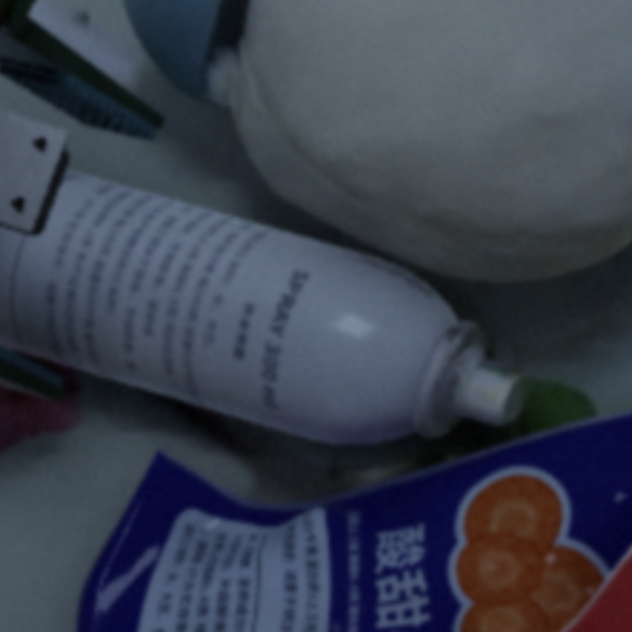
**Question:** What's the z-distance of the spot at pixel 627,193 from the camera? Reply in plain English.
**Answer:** Looks like 1.18 meters.

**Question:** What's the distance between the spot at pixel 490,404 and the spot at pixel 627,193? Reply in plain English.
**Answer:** Best guess: 0.07 meters.

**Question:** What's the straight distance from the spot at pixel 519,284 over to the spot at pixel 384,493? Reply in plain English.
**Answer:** My estimate is 0.07 meters.

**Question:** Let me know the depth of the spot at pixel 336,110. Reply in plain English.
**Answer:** Close to 1.19 meters.

